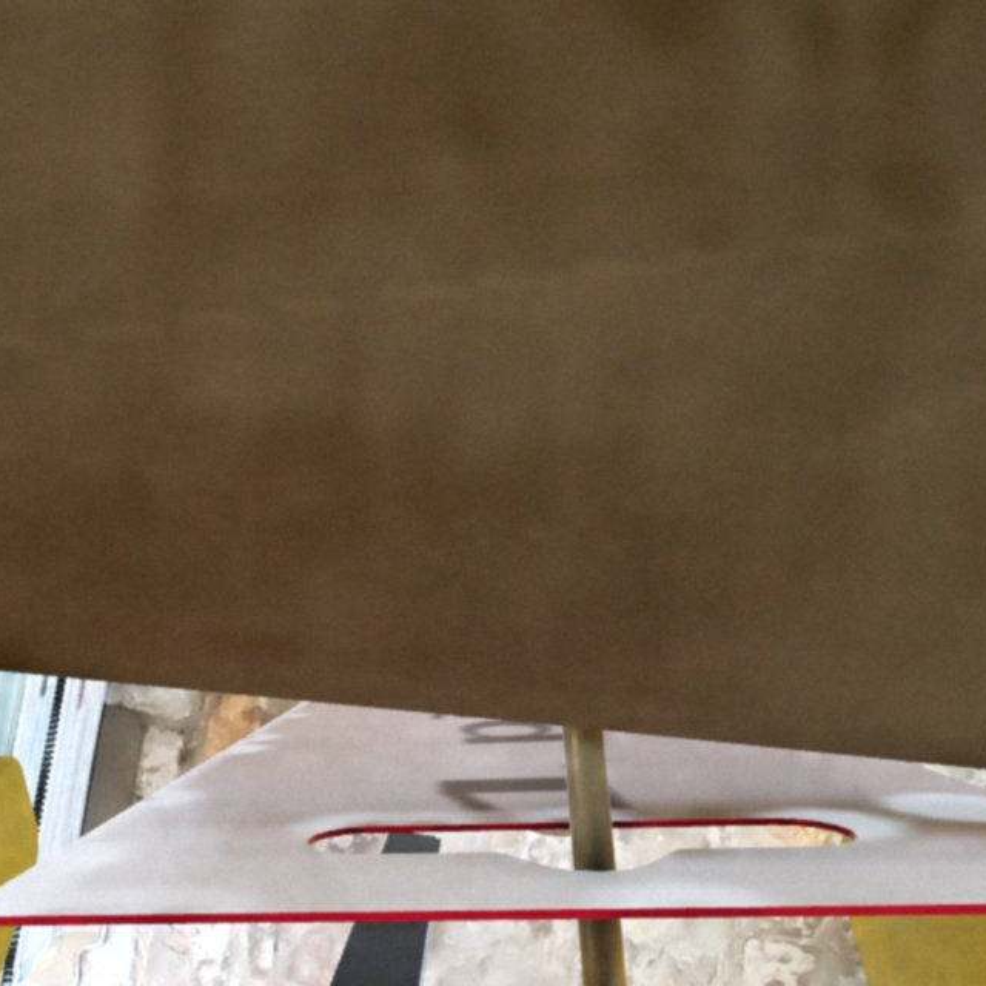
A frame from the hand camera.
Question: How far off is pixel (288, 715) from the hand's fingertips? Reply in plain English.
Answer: About 33 mm from pixel (288, 715).

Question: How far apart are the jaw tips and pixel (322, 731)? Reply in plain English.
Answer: 15 mm, roughly.

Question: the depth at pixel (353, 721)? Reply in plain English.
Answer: Close to 112 mm.

